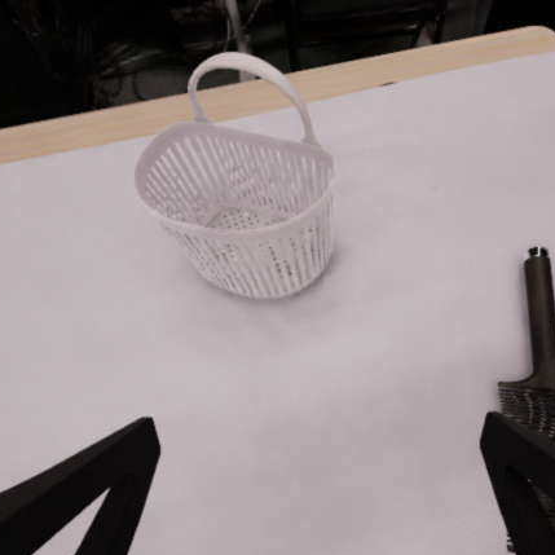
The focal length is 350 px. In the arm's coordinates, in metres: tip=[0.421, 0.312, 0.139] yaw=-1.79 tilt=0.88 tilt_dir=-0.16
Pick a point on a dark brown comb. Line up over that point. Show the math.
Dark brown comb: at (544, 369)
Going straight down, the gripper lands at: (339, 455)
Error right in the image: about 0.146 m
Error up in the image: about 0.052 m
Image right, in the arm's axes = (cos(yaw), sin(yaw)) = (cos(-1.79), sin(-1.79)) = (-0.217, -0.976)
Image up, in the arm's axes = (-sin(yaw), cos(yaw)) = (0.976, -0.217)
Move = error right * image right + error up * image up = 0.146 * (-0.217, -0.976) + 0.052 * (0.976, -0.217) = (0.019, -0.154) m
Goal = tip + move = (0.421, 0.312) + (0.019, -0.154) = (0.440, 0.158) m
Distance to move = sqrt(0.019^2 + (-0.154)^2) = 0.155 m
Lined up before moving (within 0.02 m)? 0.155 >= 0.02, so no
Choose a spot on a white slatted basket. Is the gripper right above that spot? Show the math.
White slatted basket: at (206, 237)
Going straight down, the gripper lands at: (339, 455)
Error right in the image: about -0.078 m
Error up in the image: about 0.125 m
Image right, in the arm's axes = (cos(yaw), sin(yaw)) = (cos(-1.79), sin(-1.79)) = (-0.217, -0.976)
Image up, in the arm's axes = (-sin(yaw), cos(yaw)) = (0.976, -0.217)
Move = error right * image right + error up * image up = -0.078 * (-0.217, -0.976) + 0.125 * (0.976, -0.217) = (0.139, 0.049) m
Goal = tip + move = (0.421, 0.312) + (0.139, 0.049) = (0.560, 0.361) m
Distance to move = sqrt(0.139^2 + 0.049^2) = 0.147 m
Lined up (within 0.02 m)? 0.147 >= 0.02, so no
